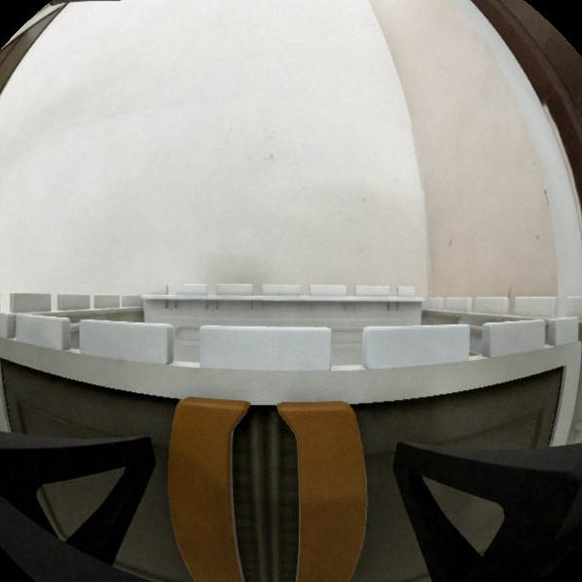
Q: Ranking pixel (218, 253) and pixel (425, 341) by distance from the camera, which comes out farther?
A: pixel (218, 253)
Q: Pixel (235, 377) to pixel (95, 523), how far (meters)? No need to be exact.
A: 0.08
Q: How far into the scene is pixel (235, 377), counting from the camera (meters)? No need to be exact.
A: 0.10
Q: the depth at pixel (95, 523) (meters)? No need to be exact.
A: 0.04
Q: Work out how far pixel (117, 364) is from the camera's viewpoint. Use meters. No need to be exact.
A: 0.10
